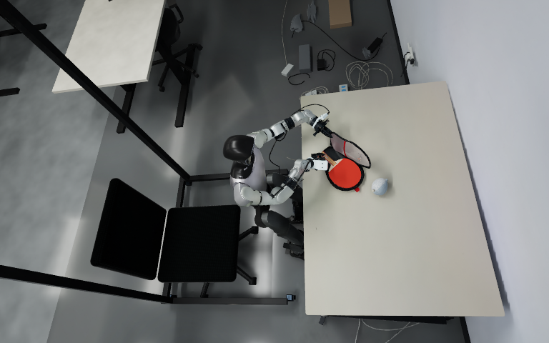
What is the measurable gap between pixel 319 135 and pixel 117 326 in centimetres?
199.8

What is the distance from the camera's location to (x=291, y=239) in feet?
6.41

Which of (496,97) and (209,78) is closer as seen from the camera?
(496,97)

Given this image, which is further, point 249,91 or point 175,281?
point 249,91

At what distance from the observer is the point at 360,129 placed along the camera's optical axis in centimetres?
185.3

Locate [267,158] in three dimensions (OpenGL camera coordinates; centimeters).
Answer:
(-5.6, 10.3, -278.4)

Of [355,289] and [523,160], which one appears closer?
[523,160]

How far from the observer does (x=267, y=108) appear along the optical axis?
9.837 ft

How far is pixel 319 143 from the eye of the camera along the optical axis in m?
1.87

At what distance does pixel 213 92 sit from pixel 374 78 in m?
1.47

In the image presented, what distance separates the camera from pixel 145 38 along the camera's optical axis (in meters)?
2.63

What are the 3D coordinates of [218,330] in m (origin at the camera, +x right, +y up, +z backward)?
(-0.381, -1.080, -2.300)

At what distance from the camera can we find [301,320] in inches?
87.44

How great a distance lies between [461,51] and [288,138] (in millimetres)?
1457

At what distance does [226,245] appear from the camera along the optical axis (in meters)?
2.05

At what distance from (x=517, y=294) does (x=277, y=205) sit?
62.44 inches

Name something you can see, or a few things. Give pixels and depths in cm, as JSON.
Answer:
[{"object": "black table tennis paddle case", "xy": [359, 157], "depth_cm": 168.8}, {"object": "red table tennis paddle", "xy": [347, 176], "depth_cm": 173.2}]

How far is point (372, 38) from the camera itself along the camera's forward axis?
3.09 meters
